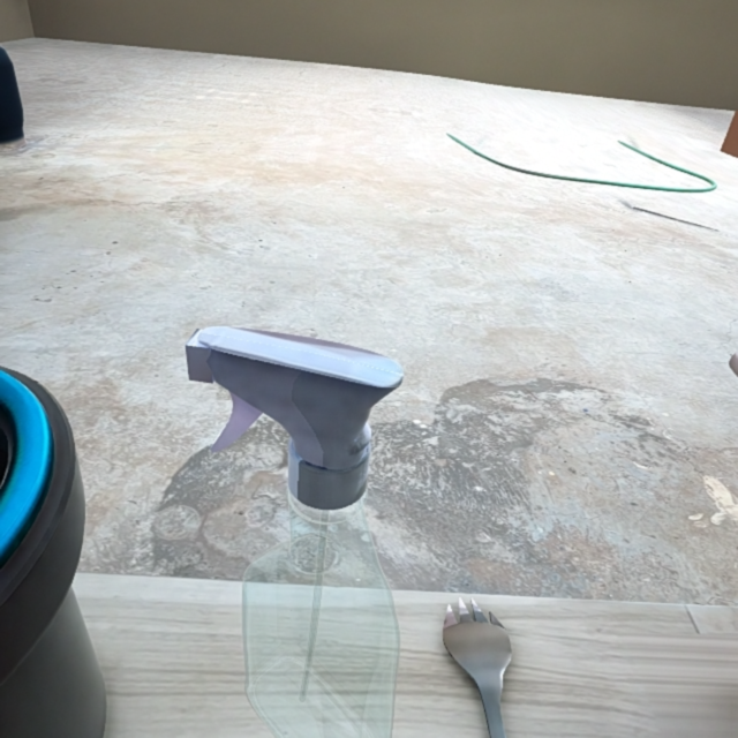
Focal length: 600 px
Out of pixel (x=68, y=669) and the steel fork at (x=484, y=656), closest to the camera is pixel (x=68, y=669).
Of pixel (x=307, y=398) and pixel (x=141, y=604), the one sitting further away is pixel (x=141, y=604).
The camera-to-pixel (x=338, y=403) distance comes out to 0.220 metres.
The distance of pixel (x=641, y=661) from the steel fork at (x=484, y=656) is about 0.116 metres.
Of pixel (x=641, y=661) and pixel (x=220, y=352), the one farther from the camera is pixel (x=641, y=661).
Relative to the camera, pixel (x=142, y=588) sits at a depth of 0.439 metres.
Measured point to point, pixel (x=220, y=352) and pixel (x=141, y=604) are 0.291 metres apart.
